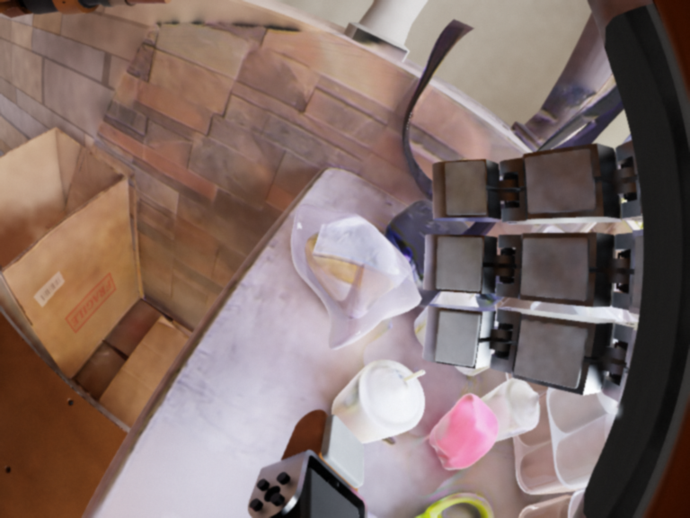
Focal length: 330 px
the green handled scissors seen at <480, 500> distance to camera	0.148 meters
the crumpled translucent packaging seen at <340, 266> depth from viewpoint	0.201 meters
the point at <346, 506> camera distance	0.086 meters
